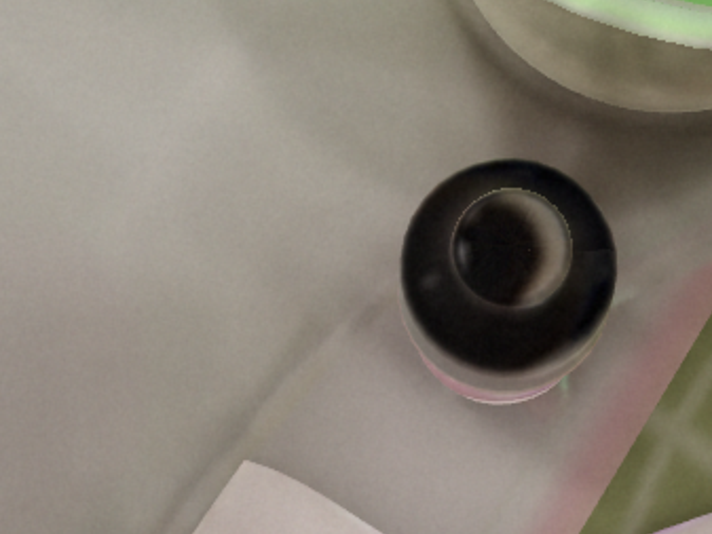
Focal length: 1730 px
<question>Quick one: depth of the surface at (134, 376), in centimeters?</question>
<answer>20</answer>
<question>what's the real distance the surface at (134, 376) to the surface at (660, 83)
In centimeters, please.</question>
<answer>7</answer>
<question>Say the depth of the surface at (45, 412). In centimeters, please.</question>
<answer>20</answer>
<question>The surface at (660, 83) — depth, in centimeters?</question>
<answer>16</answer>
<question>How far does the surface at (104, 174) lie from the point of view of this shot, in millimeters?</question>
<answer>206</answer>
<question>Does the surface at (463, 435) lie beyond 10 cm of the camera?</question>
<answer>yes</answer>
